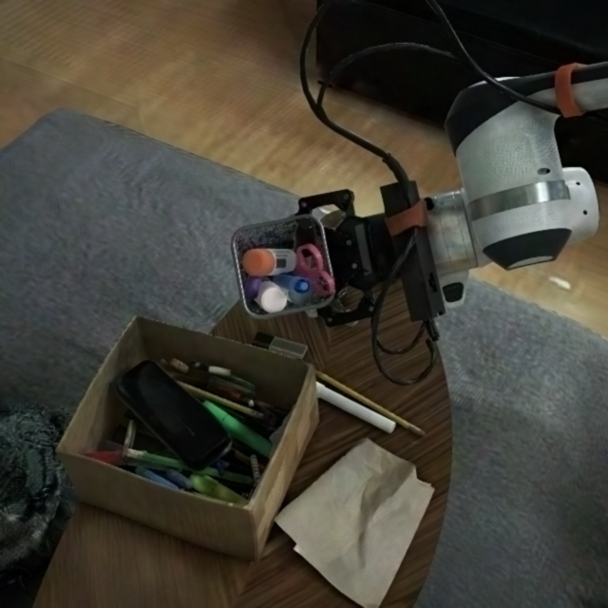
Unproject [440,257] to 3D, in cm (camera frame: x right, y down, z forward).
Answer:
(14.3, -4.8, 103.7)

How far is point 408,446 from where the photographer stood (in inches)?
45.74

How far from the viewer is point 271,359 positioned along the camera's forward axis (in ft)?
3.73

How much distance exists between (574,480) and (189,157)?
3.574ft

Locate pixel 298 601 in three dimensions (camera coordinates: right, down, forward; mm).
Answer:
(-5, 313, 1044)

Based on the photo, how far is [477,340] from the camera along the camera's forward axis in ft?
6.11

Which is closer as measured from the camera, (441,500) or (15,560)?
(441,500)

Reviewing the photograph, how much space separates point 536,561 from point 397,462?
561 millimetres

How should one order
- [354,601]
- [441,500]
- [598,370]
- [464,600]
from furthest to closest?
[598,370] > [464,600] > [441,500] > [354,601]

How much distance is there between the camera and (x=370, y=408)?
1199 millimetres

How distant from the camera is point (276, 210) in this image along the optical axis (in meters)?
2.08

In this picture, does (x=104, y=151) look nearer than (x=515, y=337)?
No

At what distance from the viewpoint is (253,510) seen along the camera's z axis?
100.0 cm

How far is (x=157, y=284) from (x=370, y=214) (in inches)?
36.24

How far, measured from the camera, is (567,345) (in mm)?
1863

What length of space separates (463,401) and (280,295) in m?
0.82

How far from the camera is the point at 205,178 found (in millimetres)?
2155
